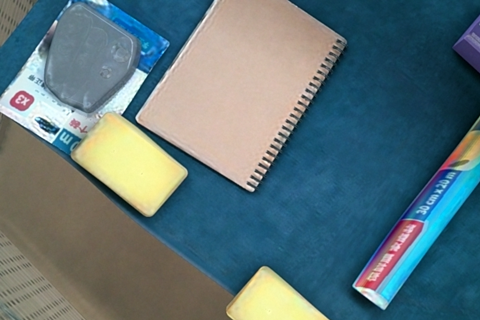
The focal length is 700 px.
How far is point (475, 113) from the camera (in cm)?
82.9
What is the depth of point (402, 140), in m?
0.826
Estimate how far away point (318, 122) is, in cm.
82.3
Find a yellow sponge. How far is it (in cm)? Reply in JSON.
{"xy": [285, 313], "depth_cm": 79.1}
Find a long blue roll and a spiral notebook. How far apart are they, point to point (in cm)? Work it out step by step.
Long blue roll: pixel (374, 278), depth ~ 78.4 cm
Spiral notebook: pixel (235, 122), depth ~ 81.0 cm
Difference across the image ~ 23.6 cm
Depth difference = 81.0 - 78.4 = 2.6 cm
Straight-line distance = sqrt(difference across the image**2 + depth difference**2) = sqrt(23.6**2 + 2.6**2) = 23.7 cm
